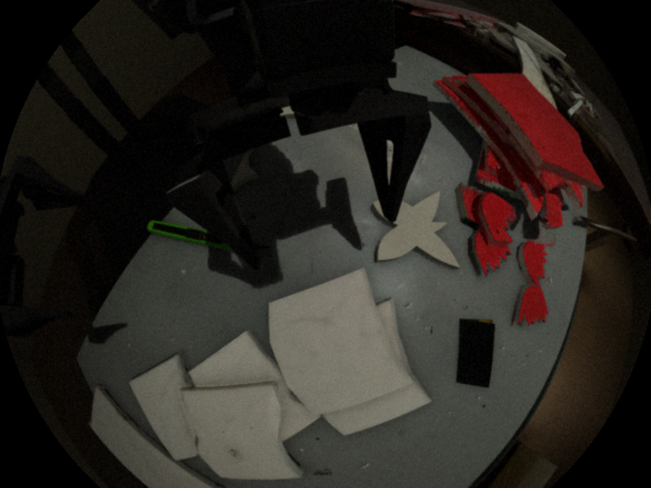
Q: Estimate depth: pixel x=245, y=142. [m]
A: It's about 0.130 metres away.
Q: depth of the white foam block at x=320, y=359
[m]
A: That's 0.170 metres.
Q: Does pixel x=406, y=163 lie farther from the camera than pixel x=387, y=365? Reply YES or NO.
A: NO
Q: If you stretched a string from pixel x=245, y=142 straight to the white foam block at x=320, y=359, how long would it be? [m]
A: The distance is about 0.170 metres.
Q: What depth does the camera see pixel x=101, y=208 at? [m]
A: 0.544 metres, roughly.
